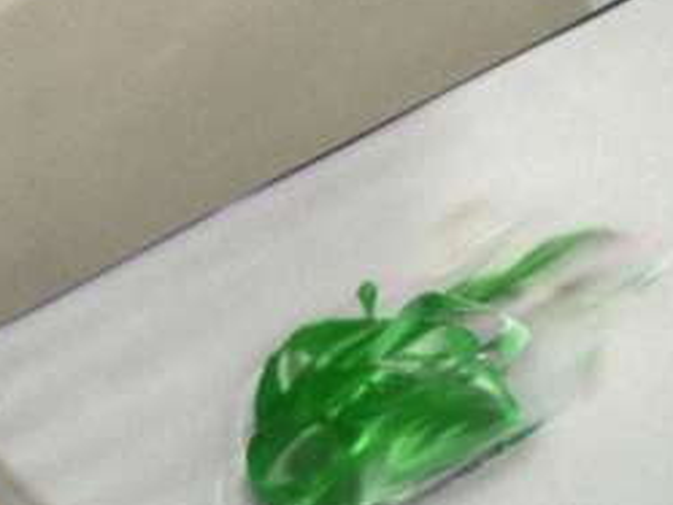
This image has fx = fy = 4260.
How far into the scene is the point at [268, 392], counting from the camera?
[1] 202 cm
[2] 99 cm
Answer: [1]
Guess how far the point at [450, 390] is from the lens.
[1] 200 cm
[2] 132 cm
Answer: [1]
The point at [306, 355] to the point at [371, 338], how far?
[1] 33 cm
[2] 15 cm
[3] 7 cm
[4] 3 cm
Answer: [4]
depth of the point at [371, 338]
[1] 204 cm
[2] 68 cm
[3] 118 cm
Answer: [1]
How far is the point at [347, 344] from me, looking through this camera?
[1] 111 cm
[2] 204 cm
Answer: [2]
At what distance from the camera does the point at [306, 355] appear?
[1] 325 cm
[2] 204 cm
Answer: [2]
